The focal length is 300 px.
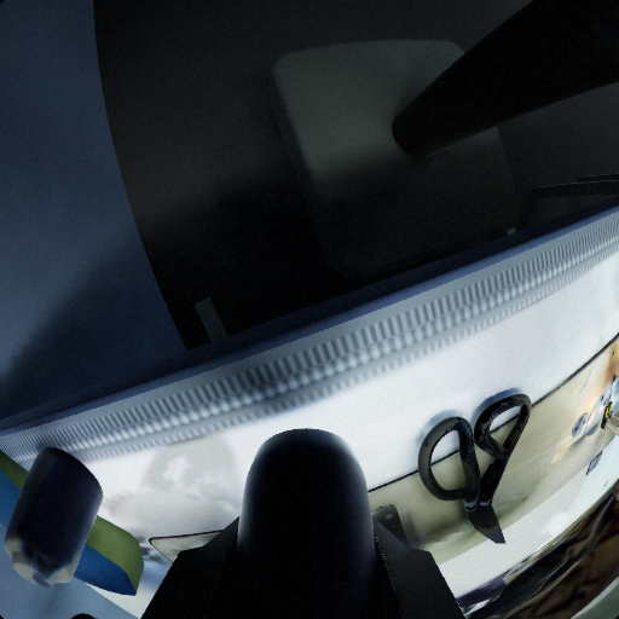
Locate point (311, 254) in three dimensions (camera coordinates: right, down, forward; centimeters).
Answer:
(0.5, -16.5, 88.7)

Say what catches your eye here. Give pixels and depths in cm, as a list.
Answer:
- tapered cylinder [69,504]: 11.1 cm
- large black scissors [479,489]: 17.4 cm

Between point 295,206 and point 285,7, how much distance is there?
0.78 meters

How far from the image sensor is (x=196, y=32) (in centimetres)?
65.9

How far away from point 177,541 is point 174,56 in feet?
3.92

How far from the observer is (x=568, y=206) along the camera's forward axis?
0.95m

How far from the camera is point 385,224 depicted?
0.64m

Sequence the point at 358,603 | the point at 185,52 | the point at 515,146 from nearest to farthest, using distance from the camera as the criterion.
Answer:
the point at 358,603 → the point at 185,52 → the point at 515,146

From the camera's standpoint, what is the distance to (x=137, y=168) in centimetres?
75.9

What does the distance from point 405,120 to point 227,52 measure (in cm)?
67.0

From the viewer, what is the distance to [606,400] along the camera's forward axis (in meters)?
0.20

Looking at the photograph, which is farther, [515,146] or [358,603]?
[515,146]

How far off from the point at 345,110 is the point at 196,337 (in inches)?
30.32

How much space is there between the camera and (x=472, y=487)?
0.560 feet

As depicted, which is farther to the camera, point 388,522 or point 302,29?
point 302,29

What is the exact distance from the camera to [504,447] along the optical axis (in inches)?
6.74

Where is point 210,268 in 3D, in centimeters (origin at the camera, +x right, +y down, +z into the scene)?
(-29.6, -12.2, 86.2)

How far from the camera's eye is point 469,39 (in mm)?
743
